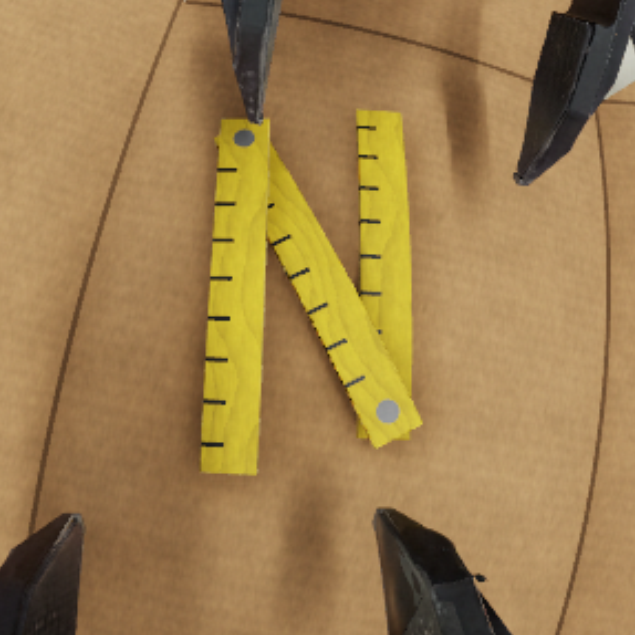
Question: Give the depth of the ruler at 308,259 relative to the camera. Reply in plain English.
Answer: It's roughly 157 millimetres from the lens.

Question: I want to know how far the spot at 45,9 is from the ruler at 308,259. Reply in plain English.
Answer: It's about 132 millimetres.

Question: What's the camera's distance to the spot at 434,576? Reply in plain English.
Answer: About 74 millimetres from the camera.

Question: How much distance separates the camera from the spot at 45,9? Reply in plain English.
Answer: Estimated at 148 millimetres.

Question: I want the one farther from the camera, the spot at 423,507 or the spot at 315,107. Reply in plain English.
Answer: I think the spot at 315,107.

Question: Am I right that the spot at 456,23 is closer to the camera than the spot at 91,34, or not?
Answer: Nope.

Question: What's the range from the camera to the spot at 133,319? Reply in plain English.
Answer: 153 millimetres, roughly.

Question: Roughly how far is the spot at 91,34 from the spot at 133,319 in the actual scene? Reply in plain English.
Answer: Roughly 108 millimetres in a straight line.

